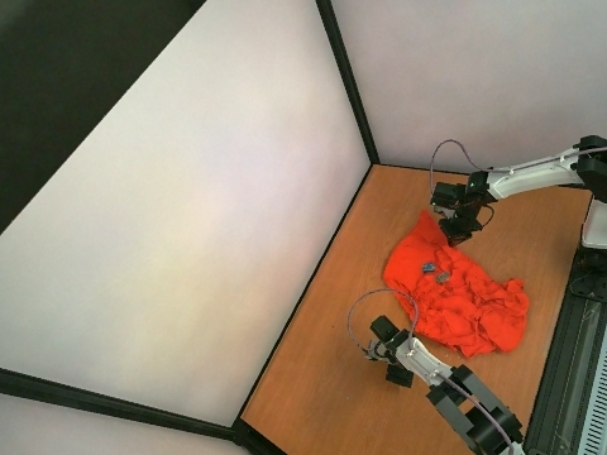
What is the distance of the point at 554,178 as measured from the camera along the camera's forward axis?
2.693ft

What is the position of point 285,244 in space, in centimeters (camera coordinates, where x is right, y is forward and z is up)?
(-6.7, 122.7, -5.8)

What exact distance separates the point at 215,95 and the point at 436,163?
97.6 cm

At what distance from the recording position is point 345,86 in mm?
1308

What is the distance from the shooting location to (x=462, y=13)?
97.3 centimetres

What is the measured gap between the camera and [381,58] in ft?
3.898

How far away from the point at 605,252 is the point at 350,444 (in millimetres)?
813

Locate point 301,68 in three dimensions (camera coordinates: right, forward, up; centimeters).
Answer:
(-1.0, 109.4, 47.9)

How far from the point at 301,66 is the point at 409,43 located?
1.052 ft

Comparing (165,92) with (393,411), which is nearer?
(165,92)

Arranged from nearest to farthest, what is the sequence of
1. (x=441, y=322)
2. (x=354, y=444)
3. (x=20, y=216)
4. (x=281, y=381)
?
(x=20, y=216) → (x=354, y=444) → (x=441, y=322) → (x=281, y=381)

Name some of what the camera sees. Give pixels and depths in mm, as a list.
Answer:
- red garment (481, 325): 1076 mm

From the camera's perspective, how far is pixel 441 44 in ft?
3.499

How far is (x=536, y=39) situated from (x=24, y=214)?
119.7 cm

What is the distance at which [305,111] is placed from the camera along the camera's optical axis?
3.795 feet

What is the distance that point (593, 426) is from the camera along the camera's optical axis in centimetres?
89.9

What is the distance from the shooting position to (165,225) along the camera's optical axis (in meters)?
0.809

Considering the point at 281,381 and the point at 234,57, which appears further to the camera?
the point at 281,381
